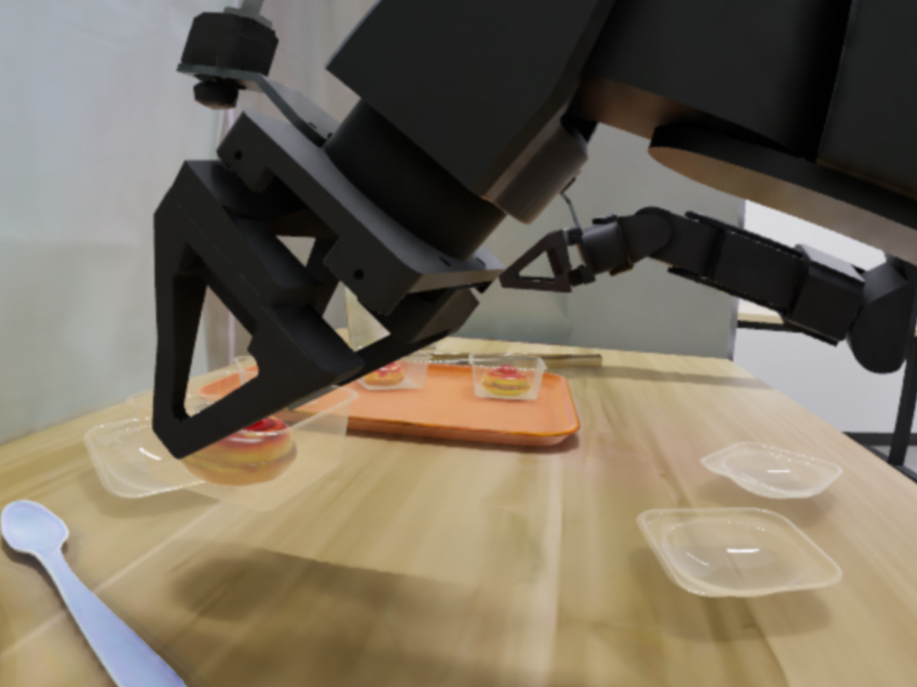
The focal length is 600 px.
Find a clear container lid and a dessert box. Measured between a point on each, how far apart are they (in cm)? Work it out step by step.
Clear container lid: pixel (702, 548), depth ≈ 23.9 cm
Dessert box: pixel (490, 382), depth ≈ 51.2 cm
Gap in the image plane ≈ 9.1 cm
Depth gap = 51.2 - 23.9 = 27.3 cm
Total distance = sqrt(gap in the image plane^2 + depth gap^2) = sqrt(9.1^2 + 27.3^2) = 28.8 cm
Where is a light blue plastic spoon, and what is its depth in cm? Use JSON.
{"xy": [126, 653], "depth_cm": 15.0}
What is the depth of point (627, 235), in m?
0.635
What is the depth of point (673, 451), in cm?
39.4
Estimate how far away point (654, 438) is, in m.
0.423
